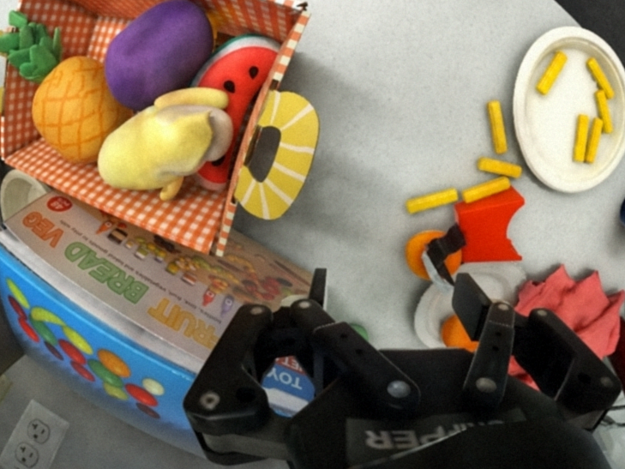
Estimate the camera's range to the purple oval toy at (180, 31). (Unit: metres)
It's about 0.16 metres away.
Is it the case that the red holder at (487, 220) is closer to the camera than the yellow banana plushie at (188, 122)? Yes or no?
no
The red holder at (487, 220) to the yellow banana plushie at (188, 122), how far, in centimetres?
That's roughly 27 centimetres.
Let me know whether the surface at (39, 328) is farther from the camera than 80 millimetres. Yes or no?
yes
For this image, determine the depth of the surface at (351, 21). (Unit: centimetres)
Roughly 22 centimetres from the viewpoint.
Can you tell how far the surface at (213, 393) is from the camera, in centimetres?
About 7 centimetres.
